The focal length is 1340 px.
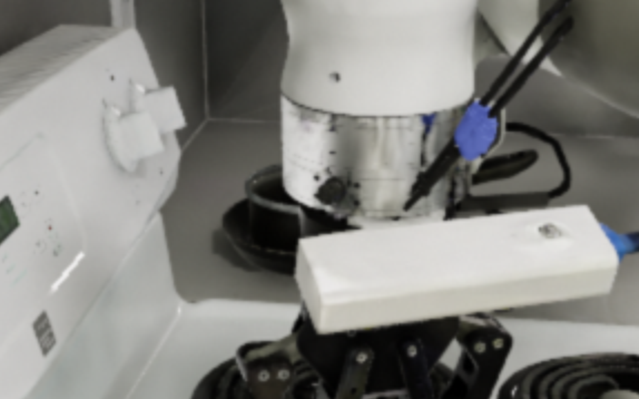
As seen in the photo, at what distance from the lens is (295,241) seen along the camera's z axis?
134.9 cm

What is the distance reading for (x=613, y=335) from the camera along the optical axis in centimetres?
121.8

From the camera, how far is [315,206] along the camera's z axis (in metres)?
0.603

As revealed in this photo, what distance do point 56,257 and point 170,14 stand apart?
2.495 feet

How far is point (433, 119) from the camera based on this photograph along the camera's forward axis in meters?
0.583

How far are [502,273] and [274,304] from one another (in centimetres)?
74.0

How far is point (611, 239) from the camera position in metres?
0.578

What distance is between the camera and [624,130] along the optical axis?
1.790 meters

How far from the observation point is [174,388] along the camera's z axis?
1.141m

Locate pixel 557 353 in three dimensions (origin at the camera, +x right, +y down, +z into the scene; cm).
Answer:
(21.7, 13.9, 120.0)

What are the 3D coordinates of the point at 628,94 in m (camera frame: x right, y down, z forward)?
(0.127, -0.043, 0.547)

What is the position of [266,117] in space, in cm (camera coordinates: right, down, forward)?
(-7.3, -11.3, 186.0)

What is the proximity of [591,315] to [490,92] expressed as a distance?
749mm

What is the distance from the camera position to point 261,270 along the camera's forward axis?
4.505ft

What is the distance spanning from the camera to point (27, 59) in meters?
1.071

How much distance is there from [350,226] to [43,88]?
17.47 inches

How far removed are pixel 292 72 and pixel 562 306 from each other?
2.462 ft

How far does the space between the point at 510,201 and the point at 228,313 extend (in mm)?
657
